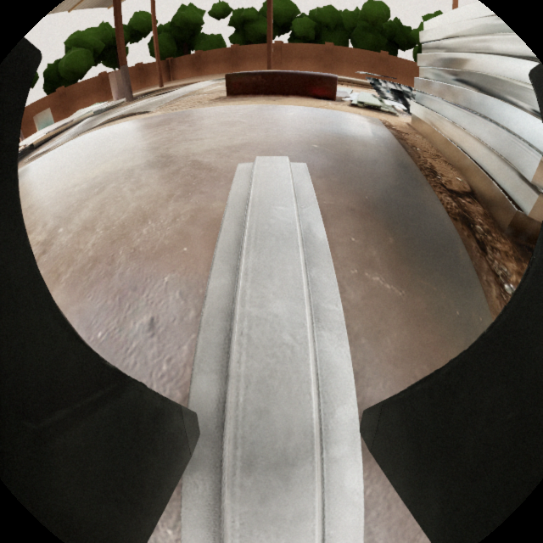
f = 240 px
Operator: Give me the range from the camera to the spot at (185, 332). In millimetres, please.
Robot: 126 millimeters
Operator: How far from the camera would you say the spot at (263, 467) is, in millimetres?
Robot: 74 millimeters
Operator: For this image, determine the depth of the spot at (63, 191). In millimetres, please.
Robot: 269 millimeters
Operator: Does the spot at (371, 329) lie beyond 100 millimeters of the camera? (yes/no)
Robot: yes
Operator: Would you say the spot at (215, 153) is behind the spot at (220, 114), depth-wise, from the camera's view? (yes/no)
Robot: no
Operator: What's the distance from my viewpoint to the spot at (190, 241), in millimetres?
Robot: 175 millimeters
